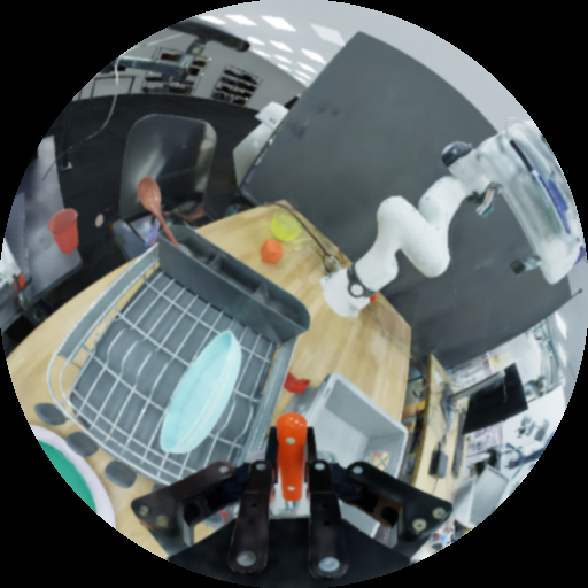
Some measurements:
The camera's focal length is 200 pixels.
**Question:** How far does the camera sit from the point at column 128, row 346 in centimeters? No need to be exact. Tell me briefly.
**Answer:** Maybe 26 centimeters.

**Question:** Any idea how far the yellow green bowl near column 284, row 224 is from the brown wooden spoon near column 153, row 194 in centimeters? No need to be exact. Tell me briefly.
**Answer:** Somewhere around 54 centimeters.

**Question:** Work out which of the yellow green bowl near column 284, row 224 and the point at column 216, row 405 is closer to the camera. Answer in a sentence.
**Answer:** The nearer one is the point at column 216, row 405.

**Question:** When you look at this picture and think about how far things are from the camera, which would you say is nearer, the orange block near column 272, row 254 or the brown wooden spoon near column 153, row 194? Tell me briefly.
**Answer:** Going with the brown wooden spoon.

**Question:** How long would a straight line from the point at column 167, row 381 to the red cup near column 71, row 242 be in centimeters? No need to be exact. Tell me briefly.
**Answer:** Looks like 39 centimeters.

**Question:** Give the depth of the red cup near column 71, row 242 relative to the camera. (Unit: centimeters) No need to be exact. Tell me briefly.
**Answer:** Estimated at 25 centimeters.

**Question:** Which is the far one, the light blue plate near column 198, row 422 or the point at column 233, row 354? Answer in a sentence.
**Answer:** That's the point at column 233, row 354.

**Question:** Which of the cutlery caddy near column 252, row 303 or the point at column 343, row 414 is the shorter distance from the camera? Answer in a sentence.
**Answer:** It looks like the cutlery caddy near column 252, row 303 is nearer.

